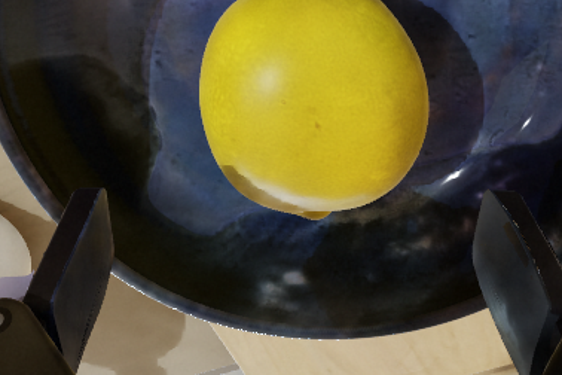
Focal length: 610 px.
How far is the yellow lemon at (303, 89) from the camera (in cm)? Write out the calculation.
True span ≈ 6.7 cm
Edges: (229, 7), (392, 188)
Span in the image = √((392 − 229)² + (188 − 7)²) = 244 px
Depth = focal length × true span / span in the image = 610 × 6.7 / 244 = 16.8 cm
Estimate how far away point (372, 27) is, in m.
0.159
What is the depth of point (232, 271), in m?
0.214
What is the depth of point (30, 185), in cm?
18.0
